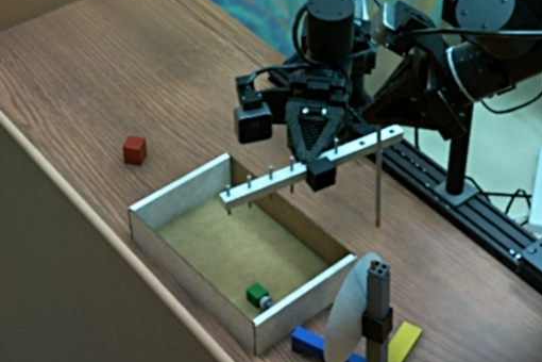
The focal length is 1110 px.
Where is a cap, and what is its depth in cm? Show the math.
Location: (133, 155)
Endpoints: (132, 164), (137, 137)
Apparent size = √((137 − 132)² + (164 − 137)²) = 27 px
True size ≈ 4.2 cm
Distance from the camera = focal length × true size / apparent size = 1110 × 4.2 / 27 = 172.7 cm
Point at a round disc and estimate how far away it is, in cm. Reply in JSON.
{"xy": [344, 338], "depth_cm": 126.6}
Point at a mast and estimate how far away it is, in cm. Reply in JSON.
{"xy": [376, 293], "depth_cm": 124.5}
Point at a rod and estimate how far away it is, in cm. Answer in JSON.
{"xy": [377, 159], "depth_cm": 115.5}
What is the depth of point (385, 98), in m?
1.093
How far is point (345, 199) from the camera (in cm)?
161.5
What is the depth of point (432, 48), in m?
1.047
